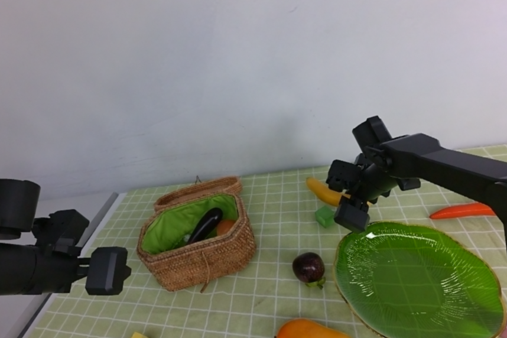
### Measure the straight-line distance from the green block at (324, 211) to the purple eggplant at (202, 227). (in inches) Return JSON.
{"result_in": 12.0}

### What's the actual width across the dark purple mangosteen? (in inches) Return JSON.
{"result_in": 2.5}

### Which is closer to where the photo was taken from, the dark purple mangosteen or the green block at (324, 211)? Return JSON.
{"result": "dark purple mangosteen"}

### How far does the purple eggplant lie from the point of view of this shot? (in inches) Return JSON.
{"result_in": 25.9}

